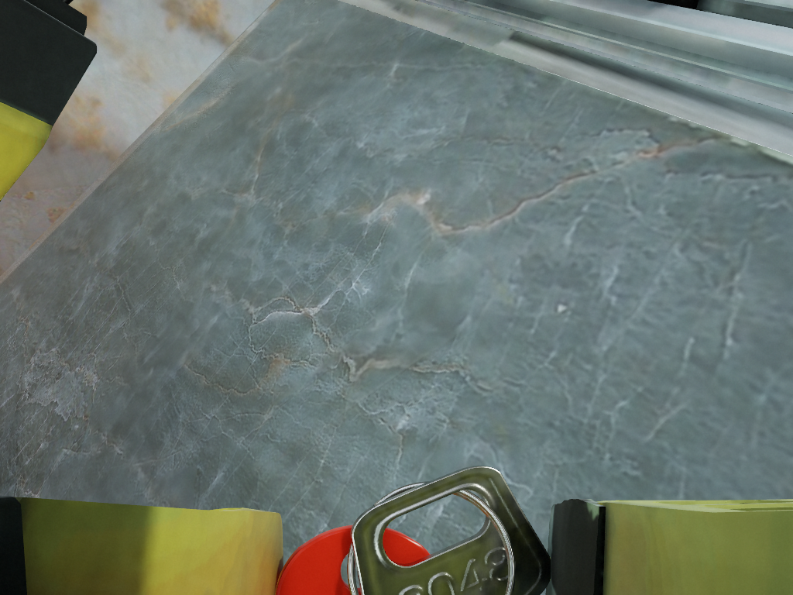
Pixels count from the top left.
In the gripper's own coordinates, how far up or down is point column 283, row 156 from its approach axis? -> For the arm to point straight at point column 283, row 156, its up/down shift in the end effector's frame is 7.7 cm up.
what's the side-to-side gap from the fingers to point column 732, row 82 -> For the fingers to line up with point column 732, row 82, the hand should shift 12.1 cm to the right.
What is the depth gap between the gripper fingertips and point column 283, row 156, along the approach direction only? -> In the pointing direction, the distance still to close between the jaws and point column 283, row 156 is 31.5 cm.
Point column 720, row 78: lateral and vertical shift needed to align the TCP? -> Aiming the tool tip at point column 720, row 78 without moving forward requires 11.9 cm to the right and 9.5 cm up.
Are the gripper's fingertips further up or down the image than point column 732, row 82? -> In the image, the gripper's fingertips appear further down.
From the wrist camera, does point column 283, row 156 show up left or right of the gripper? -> To bring the tool in line with point column 283, row 156, nudge it left.
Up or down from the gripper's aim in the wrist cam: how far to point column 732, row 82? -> Aligning the fingers with point column 732, row 82, as seen in the wrist camera, takes a vertical move of 9.3 cm up.
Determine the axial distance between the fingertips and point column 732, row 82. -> The forward distance from the fingertips along the approach axis to point column 732, row 82 is 17.8 cm.
